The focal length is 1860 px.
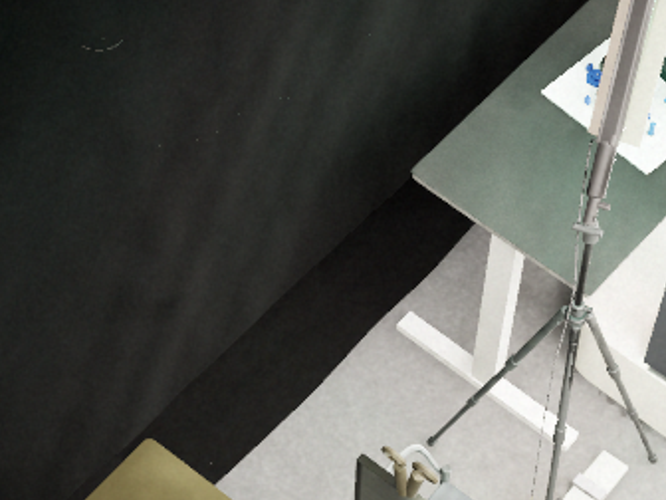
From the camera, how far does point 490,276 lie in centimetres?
508.9

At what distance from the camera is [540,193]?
490.5cm

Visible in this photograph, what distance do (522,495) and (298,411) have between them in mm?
705

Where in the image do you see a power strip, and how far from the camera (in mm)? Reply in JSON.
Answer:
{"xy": [591, 483], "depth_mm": 5331}

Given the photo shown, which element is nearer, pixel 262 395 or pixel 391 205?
pixel 262 395

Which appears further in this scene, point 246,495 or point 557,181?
point 246,495

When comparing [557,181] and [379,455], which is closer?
[557,181]

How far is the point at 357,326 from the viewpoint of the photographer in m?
5.676

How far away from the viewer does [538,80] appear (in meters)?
5.121

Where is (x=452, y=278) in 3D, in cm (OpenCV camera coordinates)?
(37.3, 9.0, 578.5)

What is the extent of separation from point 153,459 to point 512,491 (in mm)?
1294

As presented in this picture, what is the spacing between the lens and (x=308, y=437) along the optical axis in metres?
5.464

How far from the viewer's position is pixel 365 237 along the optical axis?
5.856m

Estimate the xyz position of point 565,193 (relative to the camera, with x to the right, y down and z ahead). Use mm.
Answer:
(614, -149, 4907)

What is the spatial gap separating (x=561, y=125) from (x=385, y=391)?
1030mm

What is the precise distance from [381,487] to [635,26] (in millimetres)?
1165

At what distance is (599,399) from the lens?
5550 mm

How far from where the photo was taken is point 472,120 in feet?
16.536

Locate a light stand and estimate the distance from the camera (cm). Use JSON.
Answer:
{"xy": [647, 12], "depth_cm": 413.0}
